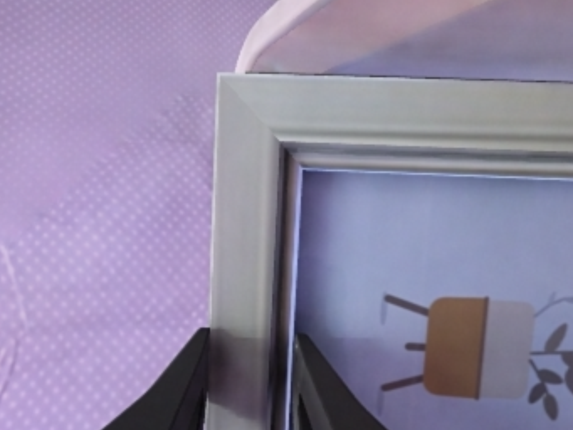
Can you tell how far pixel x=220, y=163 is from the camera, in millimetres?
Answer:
95 mm
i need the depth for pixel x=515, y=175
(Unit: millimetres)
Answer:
107 mm
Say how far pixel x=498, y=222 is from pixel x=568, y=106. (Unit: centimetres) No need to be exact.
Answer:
3 cm
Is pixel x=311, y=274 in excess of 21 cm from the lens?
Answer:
no
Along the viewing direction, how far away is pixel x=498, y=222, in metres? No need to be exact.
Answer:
0.11 m
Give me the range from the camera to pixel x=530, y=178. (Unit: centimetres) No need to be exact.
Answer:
11 cm
